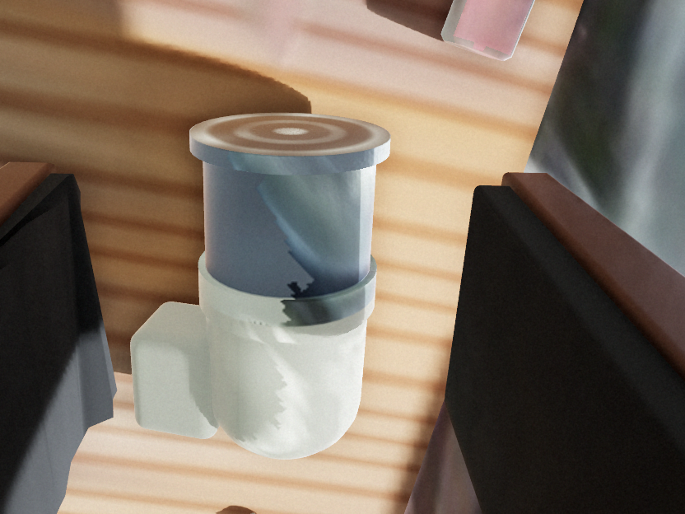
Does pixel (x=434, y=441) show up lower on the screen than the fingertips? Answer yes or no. Yes
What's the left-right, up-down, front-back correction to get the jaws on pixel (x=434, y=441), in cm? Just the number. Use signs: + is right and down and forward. [+2.4, +4.1, +2.4]
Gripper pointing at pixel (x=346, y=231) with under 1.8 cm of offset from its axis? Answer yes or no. Yes
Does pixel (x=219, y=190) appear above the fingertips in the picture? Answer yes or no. Yes
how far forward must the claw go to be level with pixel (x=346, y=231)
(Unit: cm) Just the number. 1.0
